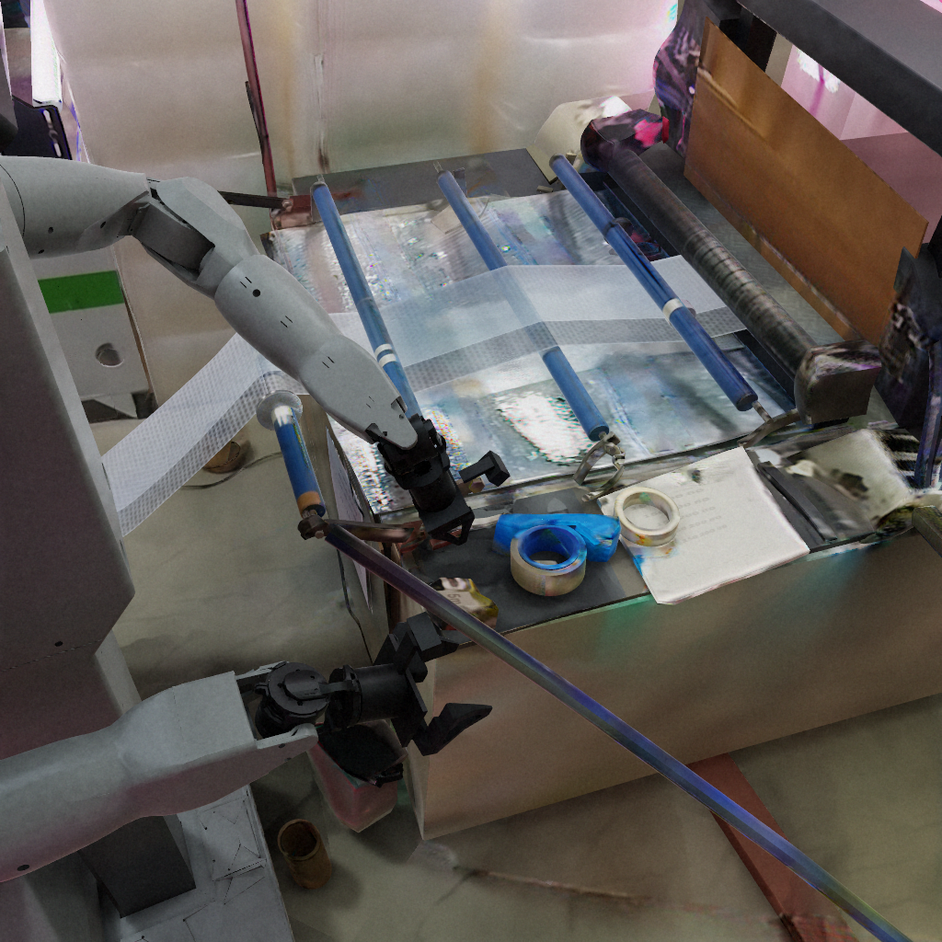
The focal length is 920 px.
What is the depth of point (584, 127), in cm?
211.6
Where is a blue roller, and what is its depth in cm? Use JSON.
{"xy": [275, 418], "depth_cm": 141.8}
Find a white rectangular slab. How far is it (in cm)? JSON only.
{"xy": [719, 551], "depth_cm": 136.8}
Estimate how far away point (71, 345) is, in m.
2.434
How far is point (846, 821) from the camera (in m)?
1.893
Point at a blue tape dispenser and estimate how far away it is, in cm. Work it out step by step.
Position in the image: (599, 541)
Edges: (499, 554), (613, 554)
Size in the image = 613 - 499 = 114 px
Actual size ≈ 16.8 cm
Depth = focal length · actual size / size in the image = 920 · 16.8 / 114 = 135.6 cm
